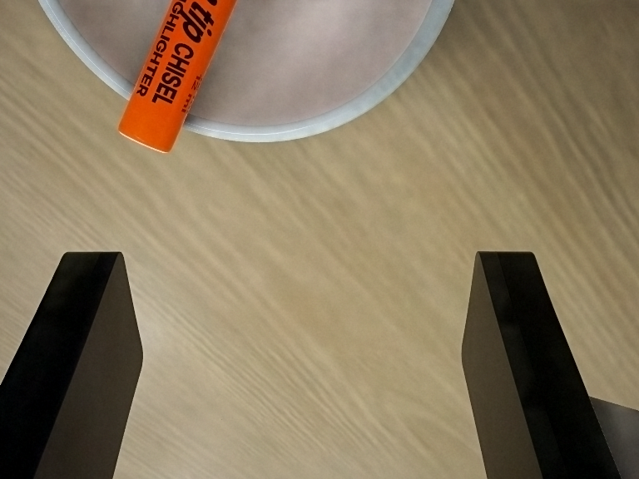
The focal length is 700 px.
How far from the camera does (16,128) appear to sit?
1.050 ft

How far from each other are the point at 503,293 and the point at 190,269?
0.936 feet

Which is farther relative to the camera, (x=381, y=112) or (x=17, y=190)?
(x=17, y=190)

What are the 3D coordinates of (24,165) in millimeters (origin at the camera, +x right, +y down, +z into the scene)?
(-140, -35, 332)

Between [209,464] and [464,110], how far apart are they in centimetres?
29.7

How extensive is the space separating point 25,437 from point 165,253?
0.948ft

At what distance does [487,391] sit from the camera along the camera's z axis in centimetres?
8.9

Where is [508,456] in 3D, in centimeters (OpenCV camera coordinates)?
(2.1, 2.4, 7.8)

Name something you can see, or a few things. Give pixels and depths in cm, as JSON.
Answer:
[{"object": "orange marker", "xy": [168, 94], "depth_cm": 21.3}]

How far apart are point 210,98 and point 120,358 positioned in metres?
0.161

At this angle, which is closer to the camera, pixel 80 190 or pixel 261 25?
pixel 261 25

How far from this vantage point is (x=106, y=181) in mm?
331

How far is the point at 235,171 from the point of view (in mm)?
318

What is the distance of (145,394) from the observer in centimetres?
42.5

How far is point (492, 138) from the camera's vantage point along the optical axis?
0.952 feet

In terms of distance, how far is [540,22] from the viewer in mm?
259

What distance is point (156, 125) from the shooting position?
21.5 centimetres

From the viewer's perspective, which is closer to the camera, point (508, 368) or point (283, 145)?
point (508, 368)
